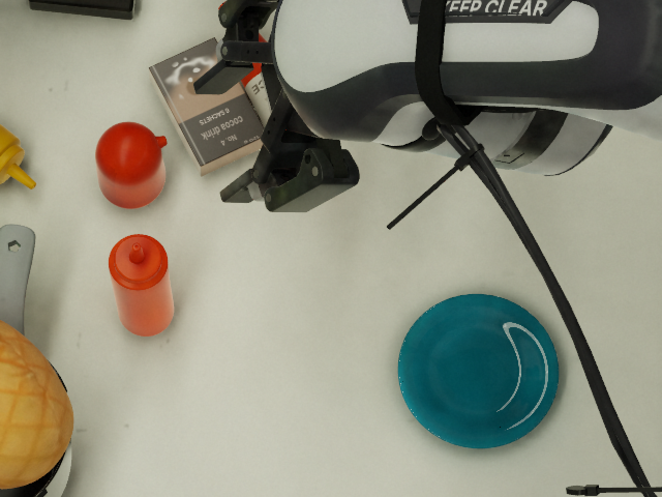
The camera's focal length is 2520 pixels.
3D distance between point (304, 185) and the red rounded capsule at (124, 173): 0.6 feet
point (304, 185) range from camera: 4.6 feet
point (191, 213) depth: 5.2 feet
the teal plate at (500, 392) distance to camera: 5.1 feet
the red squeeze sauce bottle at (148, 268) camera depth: 4.9 feet
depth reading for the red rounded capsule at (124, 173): 5.1 feet
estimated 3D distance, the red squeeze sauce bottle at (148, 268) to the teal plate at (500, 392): 0.8 feet
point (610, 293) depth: 5.2 feet
